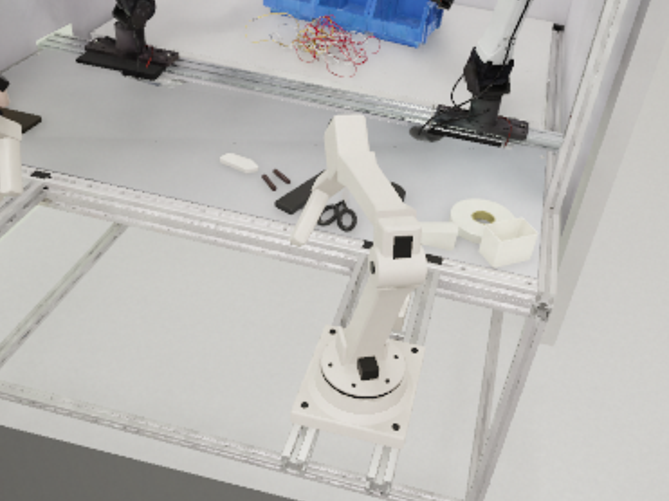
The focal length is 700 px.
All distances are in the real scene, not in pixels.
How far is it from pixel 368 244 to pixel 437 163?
0.309 m

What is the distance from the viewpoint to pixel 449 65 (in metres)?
1.757

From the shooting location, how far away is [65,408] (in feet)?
5.279

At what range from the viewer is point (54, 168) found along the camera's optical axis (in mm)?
1238

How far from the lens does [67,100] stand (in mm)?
1436

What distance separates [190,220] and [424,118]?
1.922ft

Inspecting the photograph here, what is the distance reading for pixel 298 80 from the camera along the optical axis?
1.655 meters

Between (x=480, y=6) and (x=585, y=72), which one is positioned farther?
(x=480, y=6)

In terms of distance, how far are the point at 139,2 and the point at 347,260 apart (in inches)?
31.35

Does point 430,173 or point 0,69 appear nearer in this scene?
point 430,173

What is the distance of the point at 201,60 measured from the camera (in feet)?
5.572

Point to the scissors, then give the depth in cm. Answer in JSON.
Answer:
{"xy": [336, 211], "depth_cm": 117.7}

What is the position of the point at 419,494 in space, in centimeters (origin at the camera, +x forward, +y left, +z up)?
(148.7, -18.3, -52.6)

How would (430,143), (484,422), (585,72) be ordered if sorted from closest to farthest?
(585,72) < (430,143) < (484,422)

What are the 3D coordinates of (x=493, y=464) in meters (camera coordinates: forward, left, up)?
(1.334, -0.308, -0.415)

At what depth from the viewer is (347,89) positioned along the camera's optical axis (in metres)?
1.633

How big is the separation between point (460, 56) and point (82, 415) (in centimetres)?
127.4

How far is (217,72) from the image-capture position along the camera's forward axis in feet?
5.221
